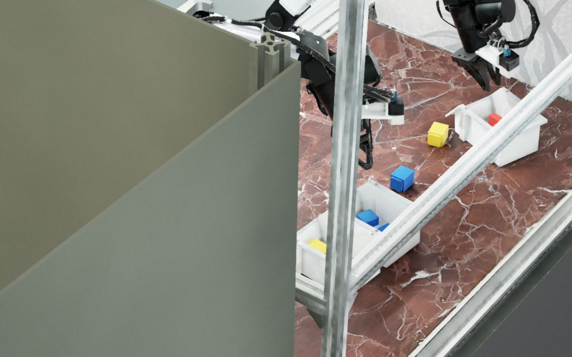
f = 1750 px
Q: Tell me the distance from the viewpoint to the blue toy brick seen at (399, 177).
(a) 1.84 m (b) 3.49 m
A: (b)
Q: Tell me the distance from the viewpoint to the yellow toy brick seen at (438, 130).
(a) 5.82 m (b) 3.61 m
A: (b)
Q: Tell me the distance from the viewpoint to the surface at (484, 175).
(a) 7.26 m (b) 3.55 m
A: (b)
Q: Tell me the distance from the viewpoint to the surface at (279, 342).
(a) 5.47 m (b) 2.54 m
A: (b)
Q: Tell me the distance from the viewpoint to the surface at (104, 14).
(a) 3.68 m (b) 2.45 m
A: (b)
